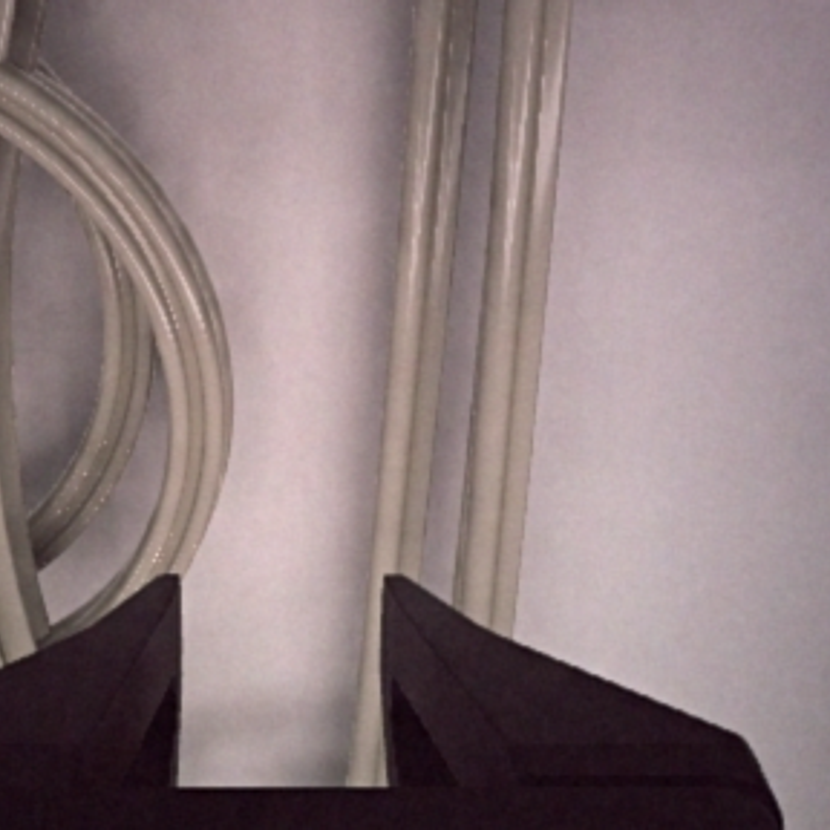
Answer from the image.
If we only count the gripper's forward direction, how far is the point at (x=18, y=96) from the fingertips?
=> 2.5 inches.
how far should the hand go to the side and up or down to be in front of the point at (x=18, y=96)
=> 1.6 inches to the left, 2.1 inches up.
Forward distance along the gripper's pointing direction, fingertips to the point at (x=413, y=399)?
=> 3.6 inches.
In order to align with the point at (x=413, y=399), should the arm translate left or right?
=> Right.
